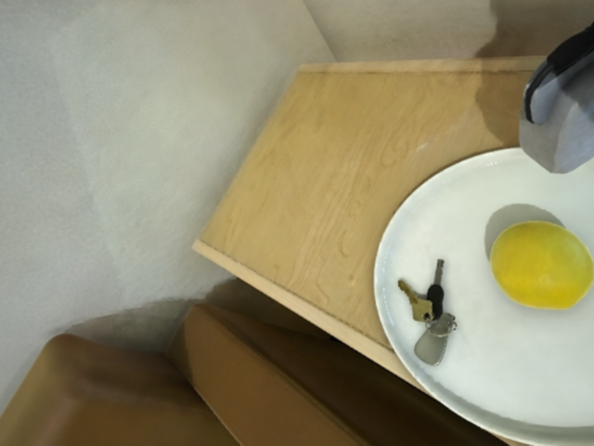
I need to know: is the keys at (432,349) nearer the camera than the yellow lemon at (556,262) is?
Nope.
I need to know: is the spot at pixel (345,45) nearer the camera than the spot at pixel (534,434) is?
Nope.
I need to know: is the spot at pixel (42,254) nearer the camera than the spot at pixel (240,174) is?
Yep.
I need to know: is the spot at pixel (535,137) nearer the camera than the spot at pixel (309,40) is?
Yep.
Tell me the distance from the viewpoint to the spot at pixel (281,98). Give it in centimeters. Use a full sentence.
Relative to the camera, the spot at pixel (281,98) sits at a depth of 62cm.
